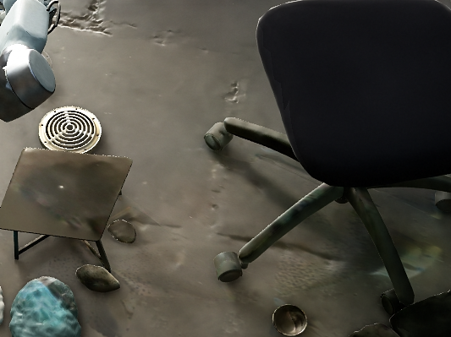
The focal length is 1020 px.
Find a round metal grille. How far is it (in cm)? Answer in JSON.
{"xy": [90, 147], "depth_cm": 236.8}
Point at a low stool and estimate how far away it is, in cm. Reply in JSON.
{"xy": [27, 204], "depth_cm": 206.8}
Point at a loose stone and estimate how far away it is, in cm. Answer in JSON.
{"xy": [121, 232], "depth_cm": 225.8}
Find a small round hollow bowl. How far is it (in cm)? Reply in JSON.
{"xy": [290, 316], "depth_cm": 219.3}
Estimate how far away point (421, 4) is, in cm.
214.4
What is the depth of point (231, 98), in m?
2.546
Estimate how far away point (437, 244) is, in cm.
237.4
